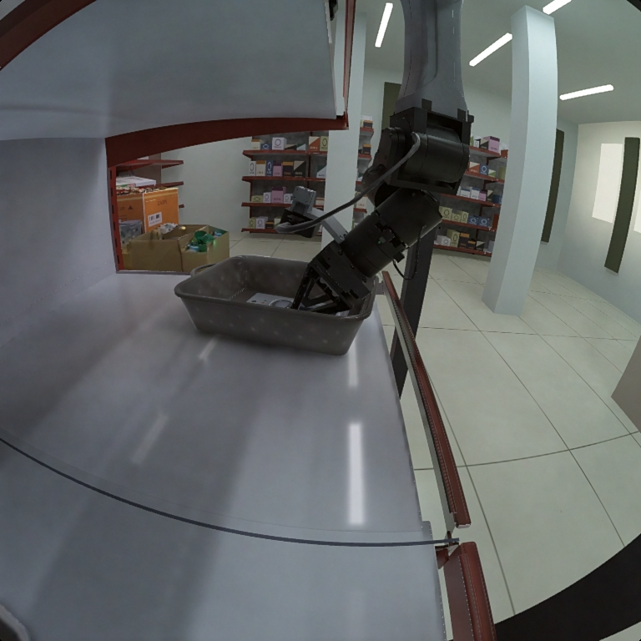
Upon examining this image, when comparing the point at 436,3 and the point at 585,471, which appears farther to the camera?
the point at 585,471

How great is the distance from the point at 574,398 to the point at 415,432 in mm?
1138

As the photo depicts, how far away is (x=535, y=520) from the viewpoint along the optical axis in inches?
30.43

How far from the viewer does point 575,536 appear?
0.664 m

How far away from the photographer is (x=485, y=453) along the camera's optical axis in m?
1.097

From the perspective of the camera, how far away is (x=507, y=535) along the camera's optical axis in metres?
0.743

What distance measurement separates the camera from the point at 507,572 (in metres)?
0.618

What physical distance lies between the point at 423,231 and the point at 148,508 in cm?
35.1

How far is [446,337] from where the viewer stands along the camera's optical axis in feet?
6.590

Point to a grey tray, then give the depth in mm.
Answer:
(239, 280), 525 mm

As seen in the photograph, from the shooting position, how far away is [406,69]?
0.237 m

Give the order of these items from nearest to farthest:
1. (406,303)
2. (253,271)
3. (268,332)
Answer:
(268,332) → (253,271) → (406,303)

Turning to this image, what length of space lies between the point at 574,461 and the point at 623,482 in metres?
0.317

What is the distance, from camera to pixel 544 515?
782 millimetres

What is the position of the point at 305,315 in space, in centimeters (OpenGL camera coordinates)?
(-1.5, 0.5, -33.0)

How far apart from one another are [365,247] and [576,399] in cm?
191.1

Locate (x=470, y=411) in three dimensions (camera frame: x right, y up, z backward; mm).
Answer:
(724, -438, -1343)

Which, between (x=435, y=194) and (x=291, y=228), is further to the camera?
(x=435, y=194)
